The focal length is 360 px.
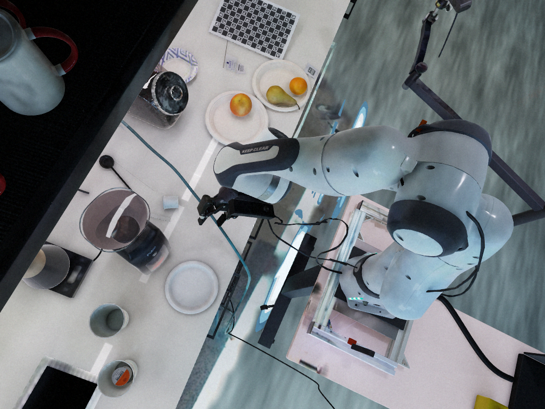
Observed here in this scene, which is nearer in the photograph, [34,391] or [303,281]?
[34,391]

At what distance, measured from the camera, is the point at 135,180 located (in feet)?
3.822

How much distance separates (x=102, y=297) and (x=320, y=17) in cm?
131.7

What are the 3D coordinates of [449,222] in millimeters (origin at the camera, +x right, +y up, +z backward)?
(229, -24, -467)

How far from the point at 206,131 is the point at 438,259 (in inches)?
34.91

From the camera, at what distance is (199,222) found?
39.71 inches

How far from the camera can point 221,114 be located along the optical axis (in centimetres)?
127.6

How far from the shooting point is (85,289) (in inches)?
41.41

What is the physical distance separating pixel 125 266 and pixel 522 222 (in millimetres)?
1139

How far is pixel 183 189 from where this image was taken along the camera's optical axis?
1182 mm

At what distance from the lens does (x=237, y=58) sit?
1.358 meters

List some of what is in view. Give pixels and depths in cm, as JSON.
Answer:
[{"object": "translucent brown cone", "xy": [101, 225], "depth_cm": 77.9}, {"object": "small white plate", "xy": [196, 286], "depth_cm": 110.1}, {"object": "power cable", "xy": [247, 271], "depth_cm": 117.4}, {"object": "checkerboard sheet", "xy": [262, 35], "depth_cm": 137.1}]

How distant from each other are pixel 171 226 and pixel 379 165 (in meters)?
0.797

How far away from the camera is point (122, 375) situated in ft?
3.127

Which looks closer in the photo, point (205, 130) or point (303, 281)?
point (205, 130)

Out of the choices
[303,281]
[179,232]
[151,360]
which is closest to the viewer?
[151,360]

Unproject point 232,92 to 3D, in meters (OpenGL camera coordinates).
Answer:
(-0.144, 0.400, -1.287)

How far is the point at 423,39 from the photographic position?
3.256 ft
